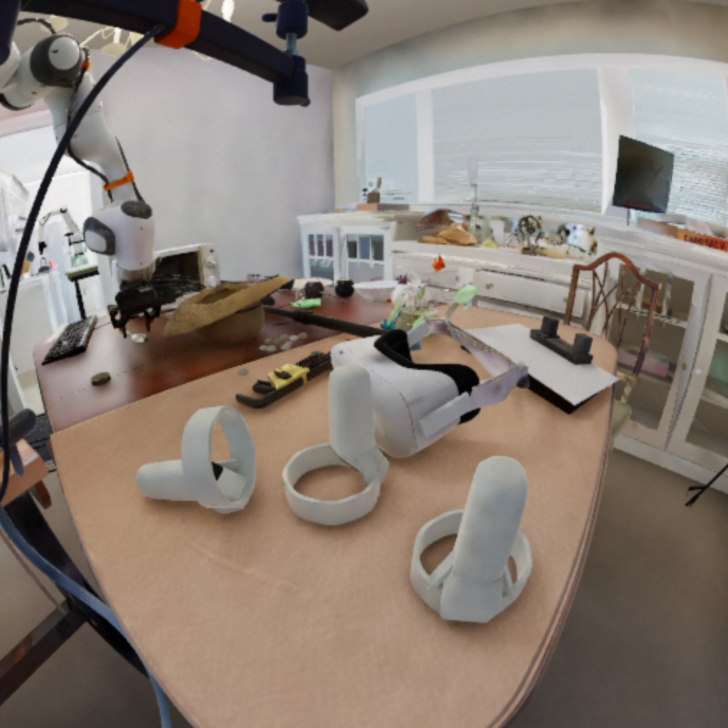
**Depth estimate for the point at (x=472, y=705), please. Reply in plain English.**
The image puts the point at (x=472, y=705) at a depth of 143 mm.

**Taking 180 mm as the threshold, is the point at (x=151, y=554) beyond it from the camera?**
yep

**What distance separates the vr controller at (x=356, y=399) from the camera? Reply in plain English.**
Relative to the camera, the vr controller at (x=356, y=399) sits at a depth of 294 mm.

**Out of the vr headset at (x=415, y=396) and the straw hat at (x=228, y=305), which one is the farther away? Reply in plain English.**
Of the pair the vr headset at (x=415, y=396) and the straw hat at (x=228, y=305), the one farther out is the straw hat.

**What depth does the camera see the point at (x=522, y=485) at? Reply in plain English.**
The camera sees the point at (x=522, y=485) at a depth of 165 mm.

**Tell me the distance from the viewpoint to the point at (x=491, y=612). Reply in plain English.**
The distance between the lens and the point at (x=491, y=612) is 182 mm.

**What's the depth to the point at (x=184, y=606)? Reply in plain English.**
The z-distance from the camera to the point at (x=184, y=606) is 208 mm.

